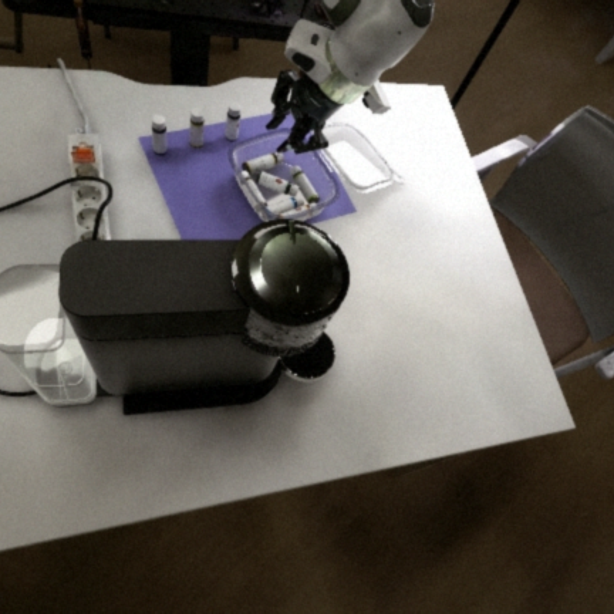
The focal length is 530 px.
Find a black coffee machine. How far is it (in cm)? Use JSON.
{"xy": [152, 331], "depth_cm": 55.0}
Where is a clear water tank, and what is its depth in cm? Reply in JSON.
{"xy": [50, 381], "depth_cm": 61.9}
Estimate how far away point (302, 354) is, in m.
0.813
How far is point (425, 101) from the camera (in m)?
1.180
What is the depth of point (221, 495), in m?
0.733
